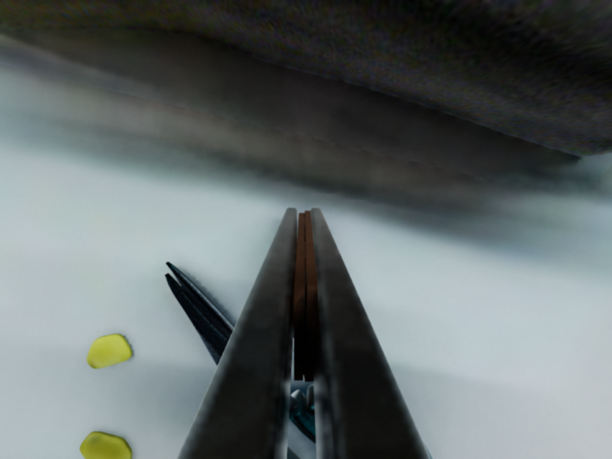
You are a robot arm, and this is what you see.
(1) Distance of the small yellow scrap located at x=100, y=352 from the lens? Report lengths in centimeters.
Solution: Approx. 9.9 cm
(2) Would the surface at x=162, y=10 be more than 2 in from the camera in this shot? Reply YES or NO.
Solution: YES
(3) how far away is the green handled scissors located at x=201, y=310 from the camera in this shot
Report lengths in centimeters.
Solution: Approx. 9.2 cm
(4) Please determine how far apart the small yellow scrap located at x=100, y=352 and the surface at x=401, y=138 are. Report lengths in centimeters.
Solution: Approx. 16.3 cm
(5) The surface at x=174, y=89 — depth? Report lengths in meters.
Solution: Approx. 0.086 m
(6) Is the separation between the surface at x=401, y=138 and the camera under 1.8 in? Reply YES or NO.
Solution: NO
